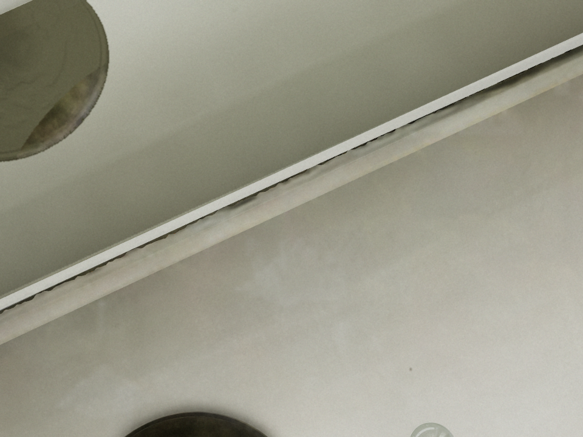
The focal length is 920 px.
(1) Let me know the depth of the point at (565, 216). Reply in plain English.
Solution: Along the camera's viewing axis, the point at (565, 216) is 0.388 meters out.
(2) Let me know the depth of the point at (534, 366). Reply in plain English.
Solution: Along the camera's viewing axis, the point at (534, 366) is 0.373 meters out.
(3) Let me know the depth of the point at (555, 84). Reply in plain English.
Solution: Along the camera's viewing axis, the point at (555, 84) is 0.402 meters out.
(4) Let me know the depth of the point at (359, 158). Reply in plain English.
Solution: Along the camera's viewing axis, the point at (359, 158) is 0.389 meters out.
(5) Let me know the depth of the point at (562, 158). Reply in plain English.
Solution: Along the camera's viewing axis, the point at (562, 158) is 0.395 meters out.
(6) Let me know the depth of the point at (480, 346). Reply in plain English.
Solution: Along the camera's viewing axis, the point at (480, 346) is 0.377 meters out.
